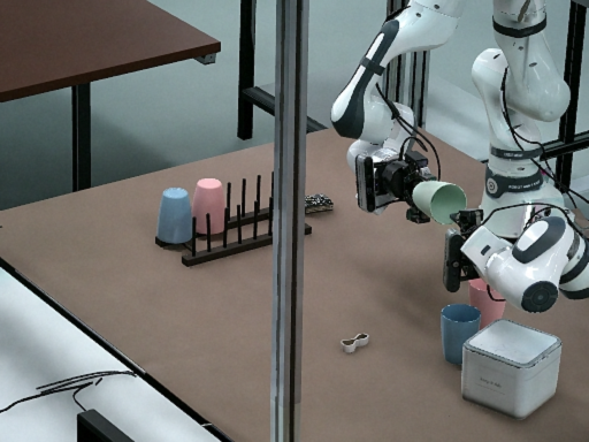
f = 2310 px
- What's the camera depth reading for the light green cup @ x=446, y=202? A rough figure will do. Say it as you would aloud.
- four hundred fifty-six centimetres
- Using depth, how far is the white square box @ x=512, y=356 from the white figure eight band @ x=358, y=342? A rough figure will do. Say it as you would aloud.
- thirty-nine centimetres
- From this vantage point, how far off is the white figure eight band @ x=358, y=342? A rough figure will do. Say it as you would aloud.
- four hundred sixty-three centimetres
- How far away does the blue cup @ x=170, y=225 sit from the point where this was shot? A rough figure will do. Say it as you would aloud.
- four hundred ninety-seven centimetres
